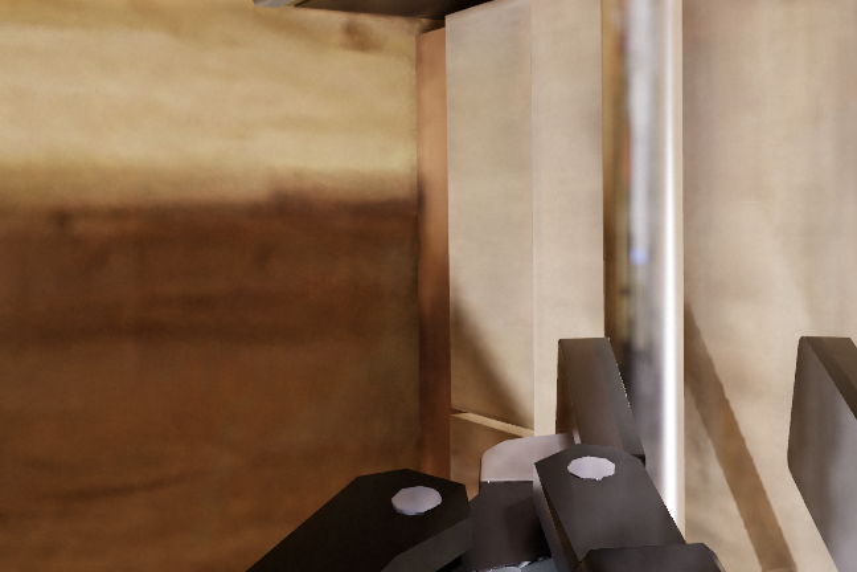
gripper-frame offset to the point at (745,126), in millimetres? I'd say 14 mm to the right, 31 mm up and 43 mm forward.
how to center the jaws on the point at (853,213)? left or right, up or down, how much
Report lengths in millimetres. That's 26 mm to the right and 22 mm up.
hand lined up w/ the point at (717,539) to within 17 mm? no
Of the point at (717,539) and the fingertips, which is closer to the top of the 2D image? The fingertips are closer to the top edge than the point at (717,539).
